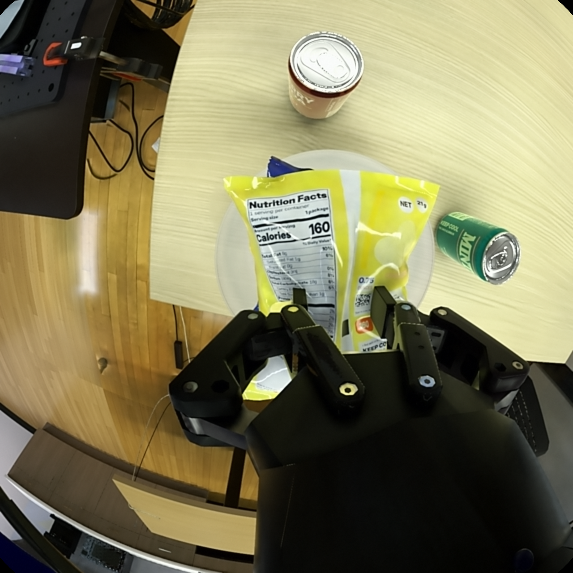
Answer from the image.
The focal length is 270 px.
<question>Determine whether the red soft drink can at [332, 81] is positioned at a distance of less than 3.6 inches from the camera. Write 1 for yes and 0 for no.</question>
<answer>0</answer>
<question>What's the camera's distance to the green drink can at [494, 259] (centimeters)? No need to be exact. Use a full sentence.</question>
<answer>The green drink can at [494, 259] sits 21 centimeters from the camera.</answer>
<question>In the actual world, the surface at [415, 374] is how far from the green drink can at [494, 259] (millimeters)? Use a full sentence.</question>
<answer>The estimated distance from the green drink can at [494, 259] to the surface at [415, 374] is 213 millimeters.</answer>
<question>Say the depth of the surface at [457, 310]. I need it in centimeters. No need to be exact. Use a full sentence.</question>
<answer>In camera coordinates, the surface at [457, 310] has a depth of 34 centimeters.</answer>
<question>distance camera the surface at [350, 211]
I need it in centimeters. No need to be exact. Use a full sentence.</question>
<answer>The estimated depth of the surface at [350, 211] from the camera is 14 centimeters.</answer>
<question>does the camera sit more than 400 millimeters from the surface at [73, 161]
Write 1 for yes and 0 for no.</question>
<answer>0</answer>
